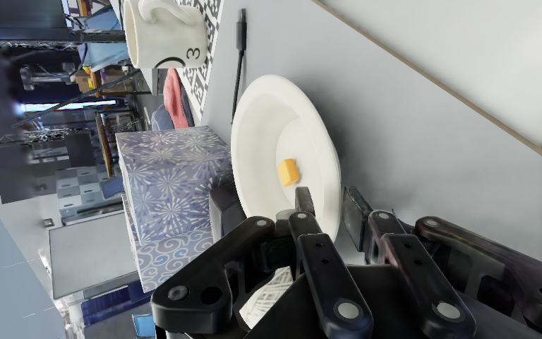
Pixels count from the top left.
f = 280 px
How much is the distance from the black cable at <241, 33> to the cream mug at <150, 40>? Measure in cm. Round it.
about 14 cm
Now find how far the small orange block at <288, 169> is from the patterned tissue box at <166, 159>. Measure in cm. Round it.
about 16 cm
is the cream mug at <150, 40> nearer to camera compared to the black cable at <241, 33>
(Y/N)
N
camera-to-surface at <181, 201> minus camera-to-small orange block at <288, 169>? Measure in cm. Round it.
about 10 cm
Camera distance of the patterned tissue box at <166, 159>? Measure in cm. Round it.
about 34 cm
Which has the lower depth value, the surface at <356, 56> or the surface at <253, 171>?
the surface at <356, 56>
